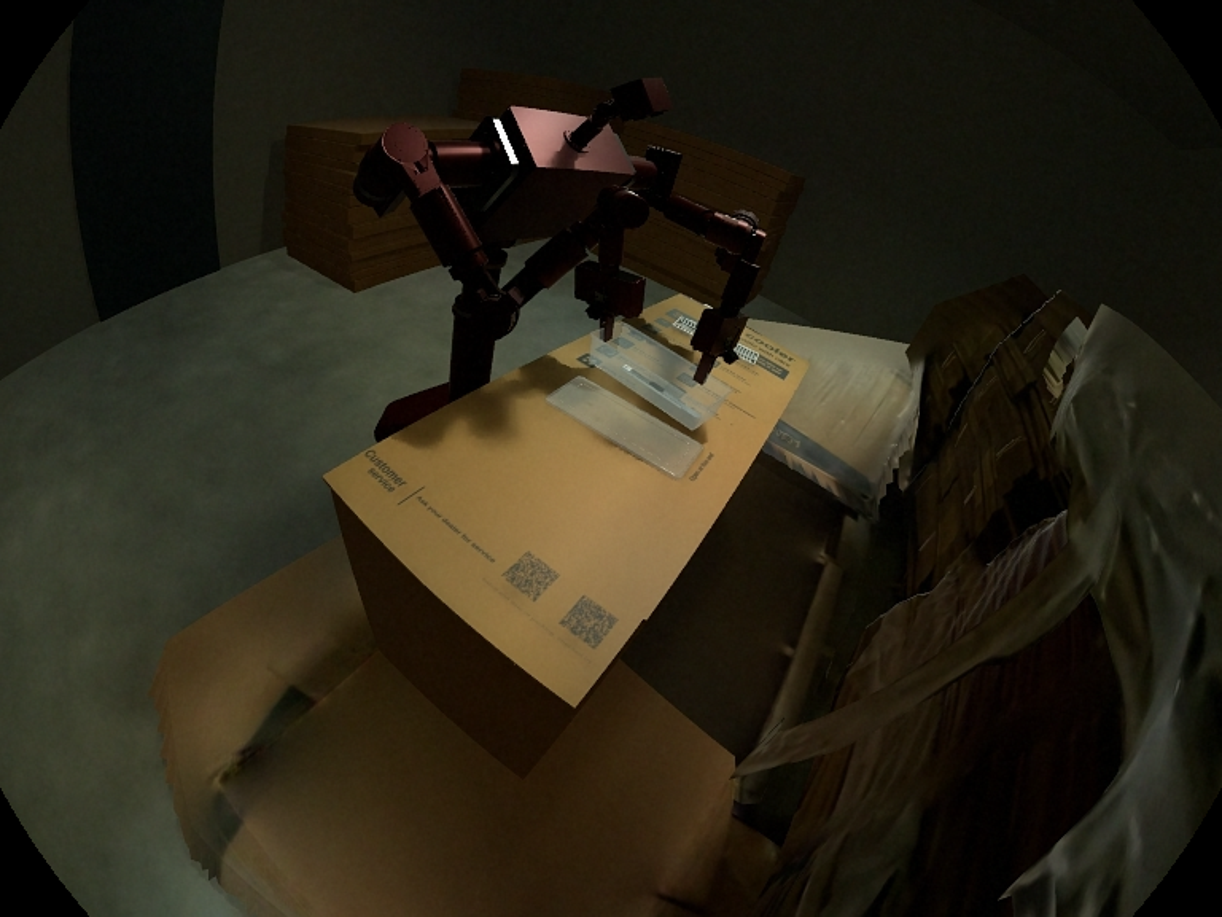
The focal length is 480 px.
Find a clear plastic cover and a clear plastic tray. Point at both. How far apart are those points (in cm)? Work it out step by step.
Clear plastic cover: at (656, 438), depth ≈ 87.2 cm
Clear plastic tray: at (635, 365), depth ≈ 88.7 cm
Gap in the image plane ≈ 14.3 cm
Depth gap = 88.7 − 87.2 = 1.5 cm
Straight-line distance = √(gap in the image plane² + depth gap²) = √(14.3² + 1.5²) = 14.4 cm
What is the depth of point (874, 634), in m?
1.373
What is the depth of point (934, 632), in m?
1.019
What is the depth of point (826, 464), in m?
1.982
